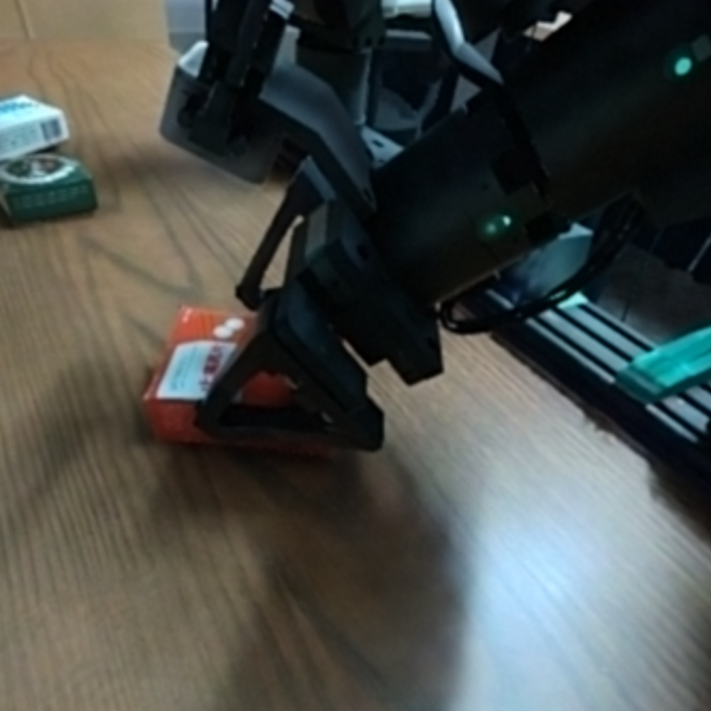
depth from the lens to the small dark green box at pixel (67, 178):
40 centimeters
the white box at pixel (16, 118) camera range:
48 centimeters
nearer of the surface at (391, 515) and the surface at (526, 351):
the surface at (391, 515)
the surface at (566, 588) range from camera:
22 centimeters
